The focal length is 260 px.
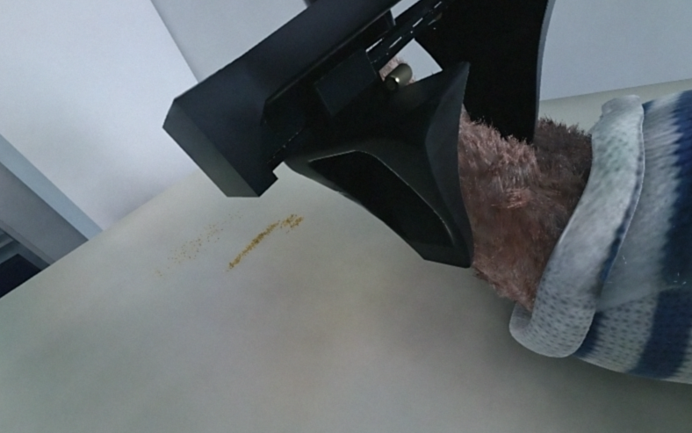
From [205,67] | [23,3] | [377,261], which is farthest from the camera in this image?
[205,67]

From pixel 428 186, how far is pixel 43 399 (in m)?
0.320

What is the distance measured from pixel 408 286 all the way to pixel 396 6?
0.337 metres

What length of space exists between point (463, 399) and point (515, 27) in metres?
0.155

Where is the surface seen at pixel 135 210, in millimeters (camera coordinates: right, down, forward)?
(-427, -14, 498)

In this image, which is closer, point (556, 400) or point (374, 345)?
point (556, 400)

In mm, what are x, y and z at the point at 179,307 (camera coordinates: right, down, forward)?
(-151, 81, 226)

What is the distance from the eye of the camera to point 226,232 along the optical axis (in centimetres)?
31.0

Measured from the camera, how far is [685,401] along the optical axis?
0.105 meters

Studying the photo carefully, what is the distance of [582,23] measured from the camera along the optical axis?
0.272 m

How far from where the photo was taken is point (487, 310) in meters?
0.150

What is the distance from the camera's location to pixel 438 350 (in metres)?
0.141

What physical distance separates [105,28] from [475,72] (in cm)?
65.0

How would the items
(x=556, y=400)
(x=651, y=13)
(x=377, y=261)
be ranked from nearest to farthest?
(x=556, y=400), (x=377, y=261), (x=651, y=13)

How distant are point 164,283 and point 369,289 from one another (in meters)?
0.223

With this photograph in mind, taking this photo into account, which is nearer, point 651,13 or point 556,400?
point 556,400

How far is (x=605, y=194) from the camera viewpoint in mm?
81

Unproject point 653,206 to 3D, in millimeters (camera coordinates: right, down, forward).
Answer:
(82, -3, 77)

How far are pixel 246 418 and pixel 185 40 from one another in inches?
26.10

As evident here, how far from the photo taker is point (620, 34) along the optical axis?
26.7cm

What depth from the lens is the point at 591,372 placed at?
0.118 metres

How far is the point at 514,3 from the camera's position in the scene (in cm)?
10.1

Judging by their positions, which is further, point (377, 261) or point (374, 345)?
point (377, 261)
